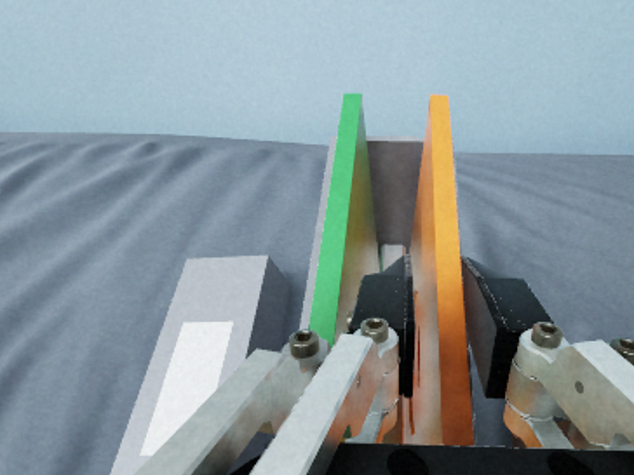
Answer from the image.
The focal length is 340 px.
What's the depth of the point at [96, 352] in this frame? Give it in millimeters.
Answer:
Depth: 367 millimeters.
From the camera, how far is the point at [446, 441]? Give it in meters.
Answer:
0.072 meters, roughly.
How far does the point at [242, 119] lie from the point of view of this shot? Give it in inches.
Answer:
I'd estimate 22.0 inches.
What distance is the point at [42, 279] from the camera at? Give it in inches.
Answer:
Approximately 17.2 inches.
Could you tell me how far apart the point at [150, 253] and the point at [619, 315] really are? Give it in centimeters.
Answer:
They're about 48.4 centimeters apart.
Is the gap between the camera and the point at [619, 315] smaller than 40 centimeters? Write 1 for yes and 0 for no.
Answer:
1
